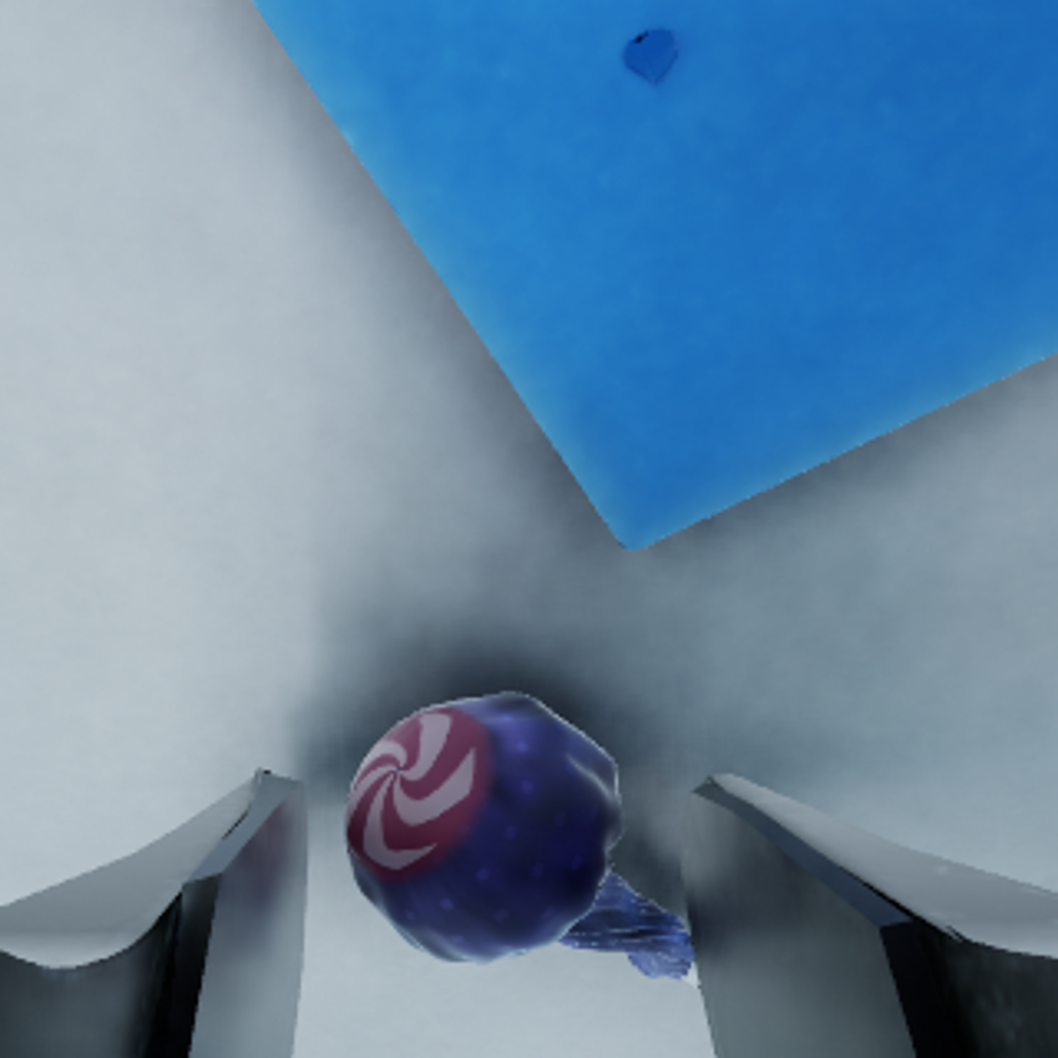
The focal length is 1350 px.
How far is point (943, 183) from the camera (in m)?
0.100
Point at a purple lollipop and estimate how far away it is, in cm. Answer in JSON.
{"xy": [497, 828], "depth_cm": 12.4}
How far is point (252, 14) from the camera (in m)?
0.105
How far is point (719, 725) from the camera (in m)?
0.146
